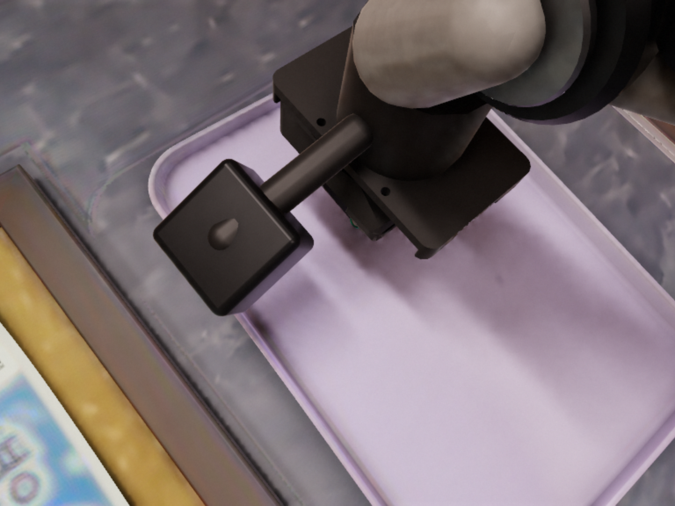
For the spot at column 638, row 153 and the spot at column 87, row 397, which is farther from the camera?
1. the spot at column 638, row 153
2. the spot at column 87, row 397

1

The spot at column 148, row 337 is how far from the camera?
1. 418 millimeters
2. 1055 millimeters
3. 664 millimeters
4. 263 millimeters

4

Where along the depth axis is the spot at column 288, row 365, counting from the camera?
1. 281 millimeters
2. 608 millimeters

1

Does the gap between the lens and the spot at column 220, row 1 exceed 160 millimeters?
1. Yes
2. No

1

